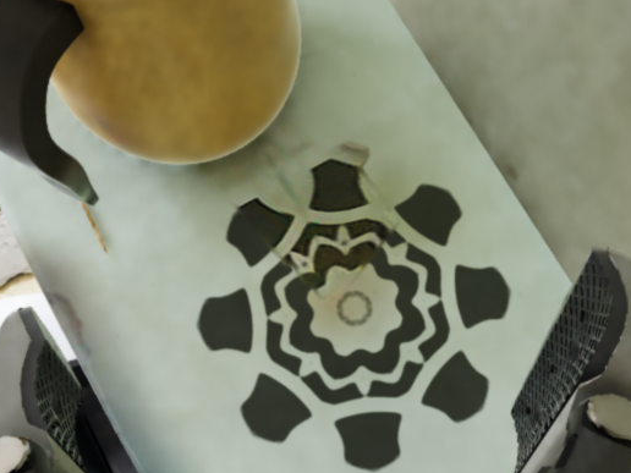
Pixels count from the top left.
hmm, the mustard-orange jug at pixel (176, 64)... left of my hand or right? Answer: Left.
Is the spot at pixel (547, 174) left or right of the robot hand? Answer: Right.
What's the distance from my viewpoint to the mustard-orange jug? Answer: 19.8 cm.
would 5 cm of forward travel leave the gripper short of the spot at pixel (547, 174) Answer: Yes.
